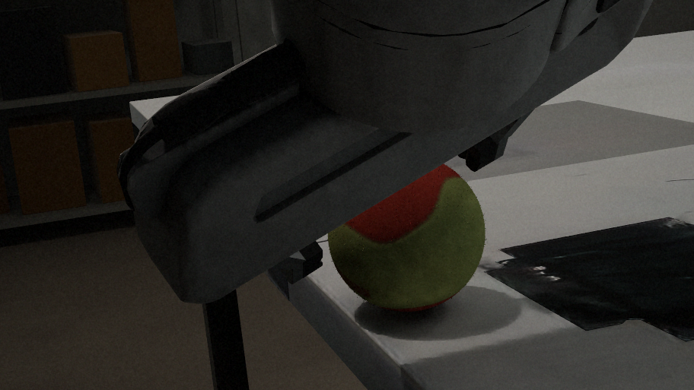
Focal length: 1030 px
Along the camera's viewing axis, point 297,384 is 227.9 cm out.
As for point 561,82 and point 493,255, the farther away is point 493,255.
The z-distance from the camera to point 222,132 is 29.9 cm.
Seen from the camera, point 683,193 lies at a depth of 59.3 cm.
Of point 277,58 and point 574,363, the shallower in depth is point 277,58.
